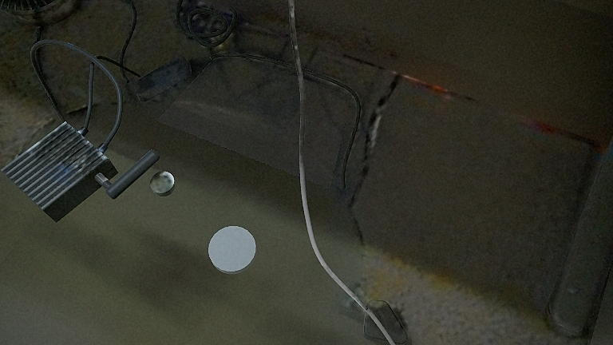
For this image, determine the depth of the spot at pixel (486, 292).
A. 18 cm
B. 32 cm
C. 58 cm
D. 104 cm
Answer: D.
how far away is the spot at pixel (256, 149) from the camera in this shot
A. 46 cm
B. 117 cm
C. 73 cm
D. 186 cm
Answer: B.
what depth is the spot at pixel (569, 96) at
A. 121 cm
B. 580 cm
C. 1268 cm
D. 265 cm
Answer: A.
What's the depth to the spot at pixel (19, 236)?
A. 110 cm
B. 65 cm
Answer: A.
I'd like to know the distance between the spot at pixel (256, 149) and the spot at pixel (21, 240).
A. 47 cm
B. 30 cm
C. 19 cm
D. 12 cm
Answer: A.
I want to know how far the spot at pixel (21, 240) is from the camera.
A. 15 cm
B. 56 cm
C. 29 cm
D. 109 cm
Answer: D.
